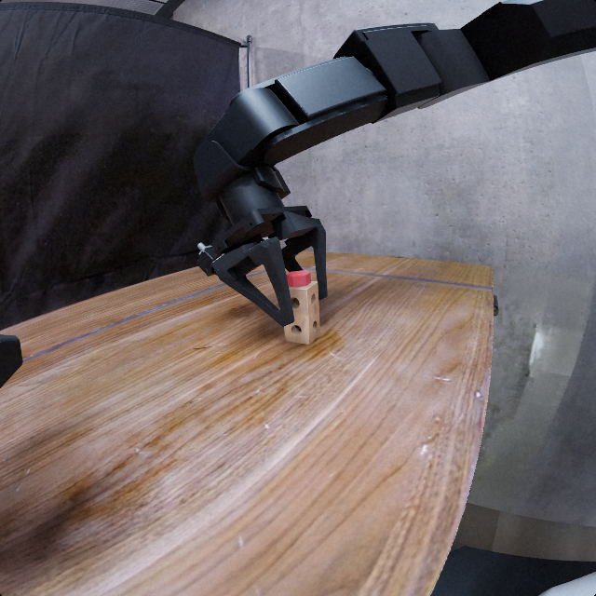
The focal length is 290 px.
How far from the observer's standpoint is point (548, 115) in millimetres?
391

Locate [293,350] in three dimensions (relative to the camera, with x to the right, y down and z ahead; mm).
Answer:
(-4, 53, 291)

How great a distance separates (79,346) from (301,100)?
1.318 ft

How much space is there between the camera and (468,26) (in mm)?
206

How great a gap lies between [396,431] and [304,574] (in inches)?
4.30

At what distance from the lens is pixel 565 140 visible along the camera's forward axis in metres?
0.386

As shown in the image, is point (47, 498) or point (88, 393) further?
point (88, 393)

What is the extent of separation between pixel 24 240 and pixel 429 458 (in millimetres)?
754

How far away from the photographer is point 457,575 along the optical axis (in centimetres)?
38.0

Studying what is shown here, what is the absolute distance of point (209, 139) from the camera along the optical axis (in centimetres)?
25.7

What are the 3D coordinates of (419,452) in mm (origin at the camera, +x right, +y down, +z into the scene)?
(74, 94, 148)

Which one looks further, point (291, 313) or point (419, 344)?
point (419, 344)

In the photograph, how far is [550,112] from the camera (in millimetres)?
385

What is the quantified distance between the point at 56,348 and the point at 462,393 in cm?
48.4

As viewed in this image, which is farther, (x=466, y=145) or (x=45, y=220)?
(x=466, y=145)

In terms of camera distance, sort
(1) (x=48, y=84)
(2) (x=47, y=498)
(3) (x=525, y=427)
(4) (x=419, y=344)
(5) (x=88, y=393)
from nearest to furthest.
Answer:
(2) (x=47, y=498)
(5) (x=88, y=393)
(4) (x=419, y=344)
(1) (x=48, y=84)
(3) (x=525, y=427)

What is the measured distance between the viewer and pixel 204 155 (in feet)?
0.836

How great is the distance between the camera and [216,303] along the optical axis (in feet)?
1.509

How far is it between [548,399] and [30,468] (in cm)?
99.5

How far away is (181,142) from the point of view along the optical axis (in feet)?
2.352

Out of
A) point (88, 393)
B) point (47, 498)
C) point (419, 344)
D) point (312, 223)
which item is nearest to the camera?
point (47, 498)

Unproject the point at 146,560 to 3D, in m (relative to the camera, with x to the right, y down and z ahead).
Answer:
(-0.072, 0.124, 0.083)

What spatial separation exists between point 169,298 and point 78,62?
0.676 metres
